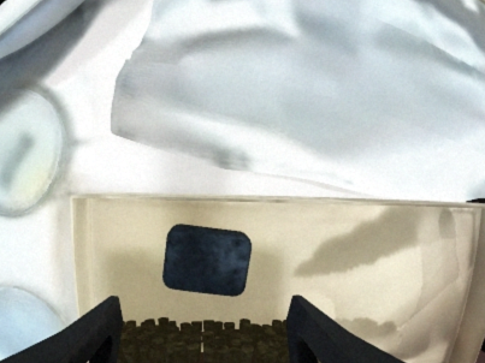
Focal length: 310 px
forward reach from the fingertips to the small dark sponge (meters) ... 0.063
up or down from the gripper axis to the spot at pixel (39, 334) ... down
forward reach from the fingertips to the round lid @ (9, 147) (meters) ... 0.108
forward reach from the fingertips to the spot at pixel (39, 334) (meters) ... 0.035
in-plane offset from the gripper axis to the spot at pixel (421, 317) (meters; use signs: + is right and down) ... [0.181, 0.090]
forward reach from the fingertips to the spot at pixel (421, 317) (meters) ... 0.066
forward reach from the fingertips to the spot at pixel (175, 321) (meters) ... 0.065
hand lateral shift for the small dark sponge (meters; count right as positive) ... -0.006
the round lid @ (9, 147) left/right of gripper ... left
